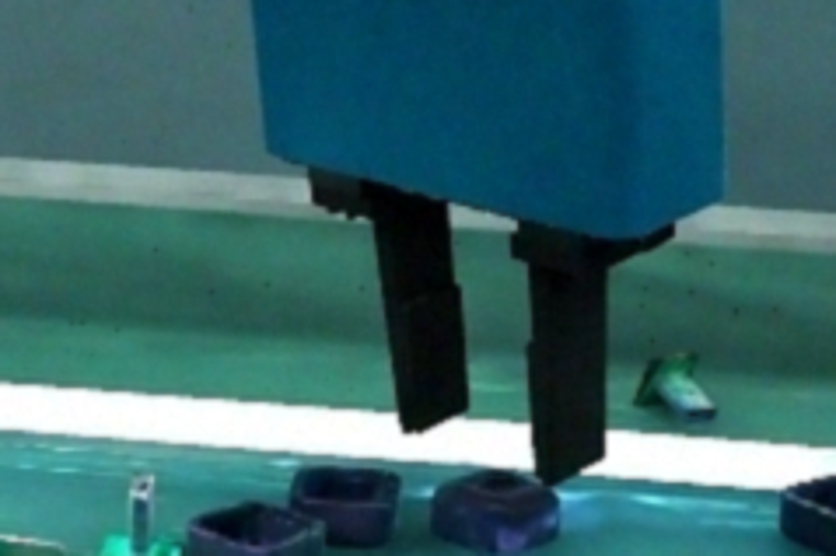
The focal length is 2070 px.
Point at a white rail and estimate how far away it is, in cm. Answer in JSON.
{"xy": [236, 424], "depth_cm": 67.9}
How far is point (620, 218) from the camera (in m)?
0.51
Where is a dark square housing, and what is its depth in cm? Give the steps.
Pixel: (484, 508)
Edges: (431, 512), (558, 512)
Size in the image = 558 - 431 = 127 px
Real size ~ 3.7 cm
Distance from the camera = focal length * real size / size in the image = 2070 * 3.7 / 127 = 60.3 cm
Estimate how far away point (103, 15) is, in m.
1.08
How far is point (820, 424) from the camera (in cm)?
73.2
